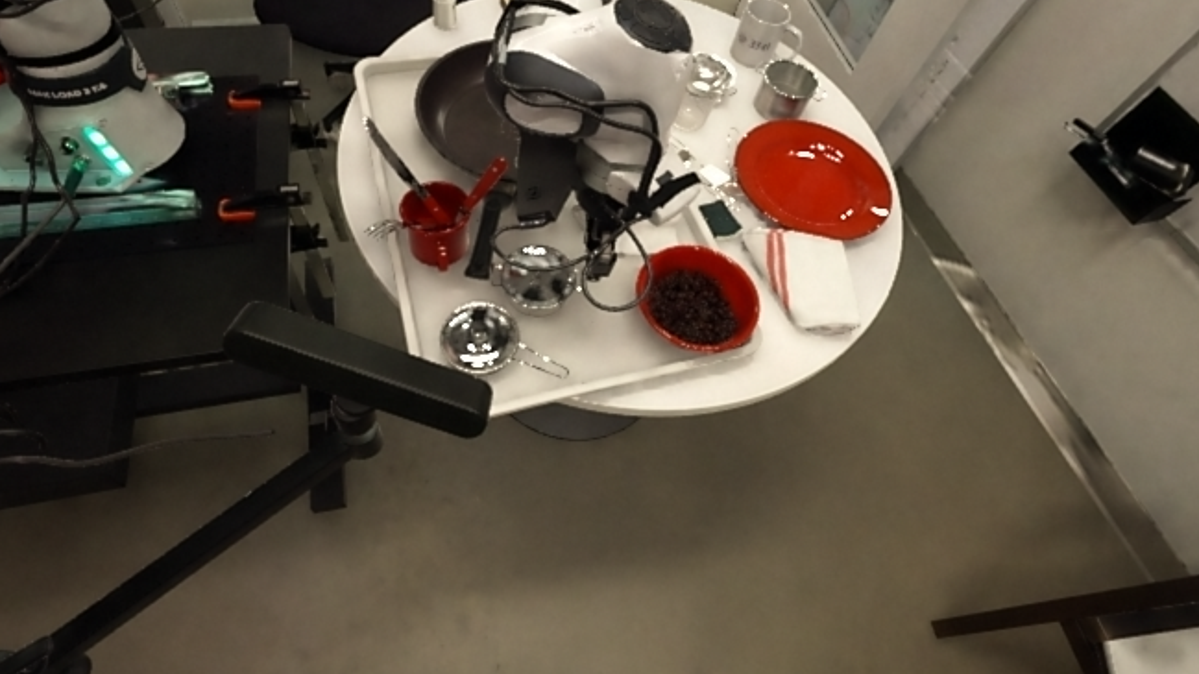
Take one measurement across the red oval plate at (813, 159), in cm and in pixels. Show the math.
True size ≈ 25.9 cm
Edges: (733, 162), (892, 195)
Size in the image = √((892 - 733)² + (195 - 162)²) = 162 px
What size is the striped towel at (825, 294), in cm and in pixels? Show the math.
True size ≈ 17.1 cm
Edges: (782, 229), (851, 332)
Size in the image = √((851 - 782)² + (332 - 229)²) = 124 px
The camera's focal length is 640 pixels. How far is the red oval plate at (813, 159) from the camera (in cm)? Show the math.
Depth = focal length · true size / size in the image = 640 · 25.9 / 162 = 102.3 cm
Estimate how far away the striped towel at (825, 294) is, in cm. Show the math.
Depth = focal length · true size / size in the image = 640 · 17.1 / 124 = 88.3 cm
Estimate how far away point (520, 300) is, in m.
0.814
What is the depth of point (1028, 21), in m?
1.584
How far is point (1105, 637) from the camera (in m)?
0.990
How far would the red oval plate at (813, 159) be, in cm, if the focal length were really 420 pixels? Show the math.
Depth = focal length · true size / size in the image = 420 · 25.9 / 162 = 67.1 cm
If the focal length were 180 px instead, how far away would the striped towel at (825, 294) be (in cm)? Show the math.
Depth = focal length · true size / size in the image = 180 · 17.1 / 124 = 24.8 cm
